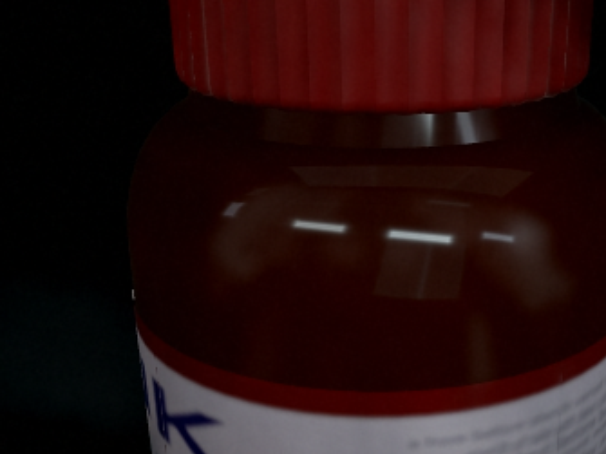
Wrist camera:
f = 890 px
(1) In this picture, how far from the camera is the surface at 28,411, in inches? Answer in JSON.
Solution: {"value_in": 4.7}
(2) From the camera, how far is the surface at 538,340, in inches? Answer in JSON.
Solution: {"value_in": 2.5}
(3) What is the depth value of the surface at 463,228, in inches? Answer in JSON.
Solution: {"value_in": 2.3}
